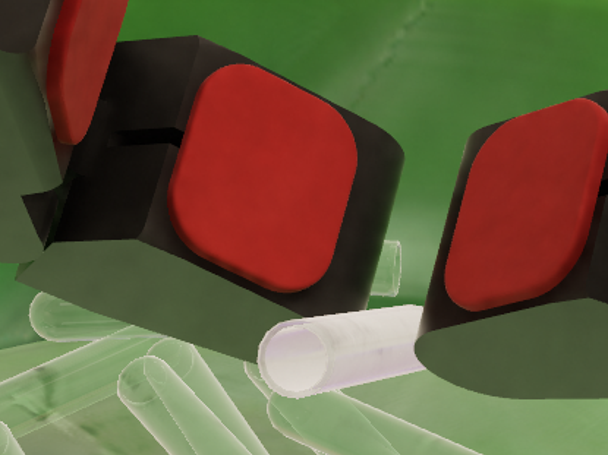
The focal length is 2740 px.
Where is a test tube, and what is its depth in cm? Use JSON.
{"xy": [309, 365], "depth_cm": 42.2}
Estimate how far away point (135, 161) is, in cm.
43.6
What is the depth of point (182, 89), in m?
0.44
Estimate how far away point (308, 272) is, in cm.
44.0
